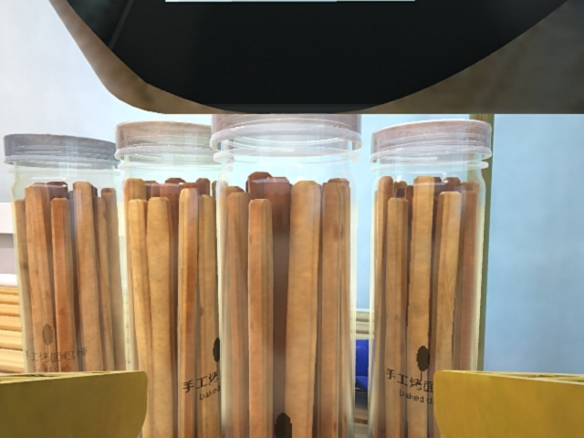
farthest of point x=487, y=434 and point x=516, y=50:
point x=487, y=434
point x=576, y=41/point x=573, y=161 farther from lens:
point x=573, y=161
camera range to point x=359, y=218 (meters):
0.479
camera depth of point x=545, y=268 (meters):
0.434
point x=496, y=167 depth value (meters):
0.436
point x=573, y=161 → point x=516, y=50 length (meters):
0.557
